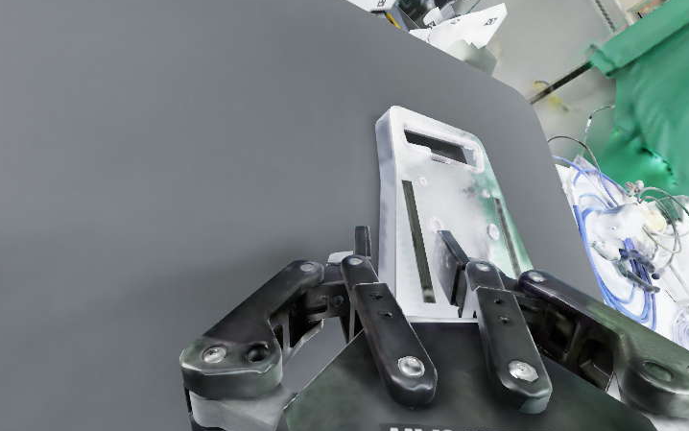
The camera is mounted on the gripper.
> I need to know which of the surface at (565, 155) and the surface at (592, 400) is farther from the camera. Format: JSON
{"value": "surface at (565, 155)"}
> I need to know which of the surface at (225, 87) and the surface at (659, 181) is farther from the camera. Format: JSON
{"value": "surface at (659, 181)"}
> I need to know which of the surface at (487, 126) and the surface at (330, 83) is farther from the camera. Format: JSON
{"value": "surface at (487, 126)"}
